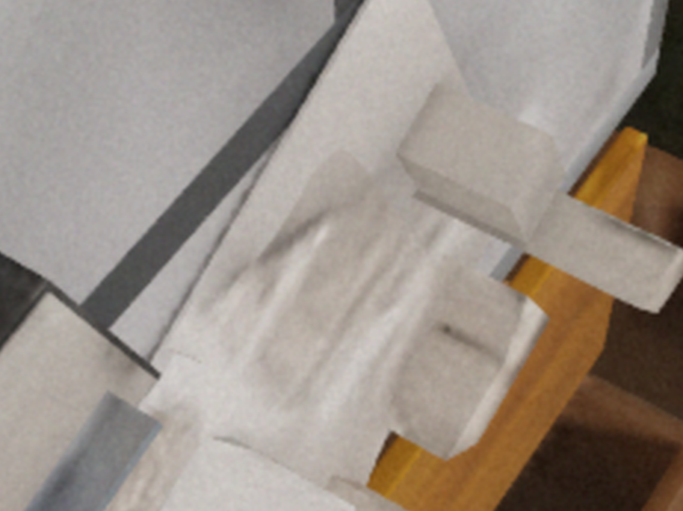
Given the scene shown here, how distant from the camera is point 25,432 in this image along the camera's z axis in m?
0.582

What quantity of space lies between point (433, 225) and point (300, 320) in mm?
241

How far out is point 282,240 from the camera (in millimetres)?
1185

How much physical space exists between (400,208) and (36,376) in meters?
0.821

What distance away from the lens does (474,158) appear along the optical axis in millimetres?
1288

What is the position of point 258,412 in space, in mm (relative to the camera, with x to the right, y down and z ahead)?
(-61, 116, 1252)

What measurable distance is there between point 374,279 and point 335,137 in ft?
0.689

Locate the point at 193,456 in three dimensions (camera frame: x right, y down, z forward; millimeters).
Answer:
(-104, 141, 1183)

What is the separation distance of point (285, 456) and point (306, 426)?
33mm

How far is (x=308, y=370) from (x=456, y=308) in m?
0.262

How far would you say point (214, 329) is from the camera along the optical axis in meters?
1.148

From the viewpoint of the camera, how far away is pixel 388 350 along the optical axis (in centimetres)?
148.0

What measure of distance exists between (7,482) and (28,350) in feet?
0.193

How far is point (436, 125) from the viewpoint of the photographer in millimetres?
1303

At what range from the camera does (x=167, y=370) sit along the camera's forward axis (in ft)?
3.604

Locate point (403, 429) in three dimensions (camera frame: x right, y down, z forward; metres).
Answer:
(0.056, 0.157, 1.530)

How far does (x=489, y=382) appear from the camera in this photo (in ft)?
5.027

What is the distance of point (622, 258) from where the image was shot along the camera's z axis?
4.405 ft
